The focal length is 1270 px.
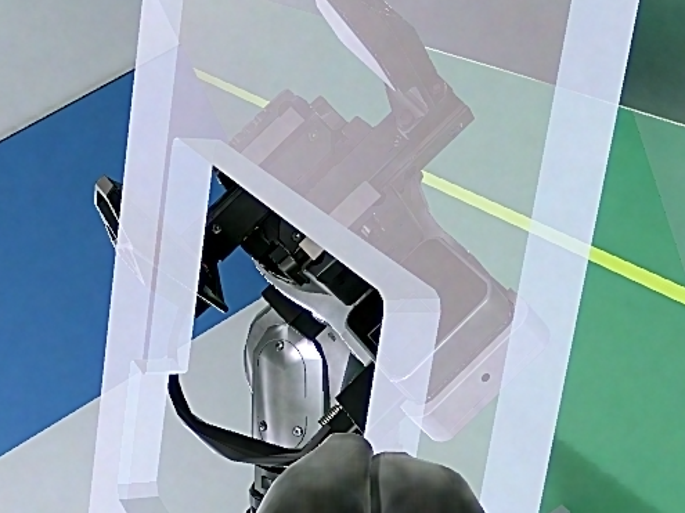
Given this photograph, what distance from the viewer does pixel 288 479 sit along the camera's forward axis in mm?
115

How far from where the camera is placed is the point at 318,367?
0.481m

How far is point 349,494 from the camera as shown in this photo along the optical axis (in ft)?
0.367

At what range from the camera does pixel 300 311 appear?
447 mm

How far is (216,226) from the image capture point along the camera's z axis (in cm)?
40.8

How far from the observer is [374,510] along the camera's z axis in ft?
0.376

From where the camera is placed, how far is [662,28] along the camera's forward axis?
522 mm
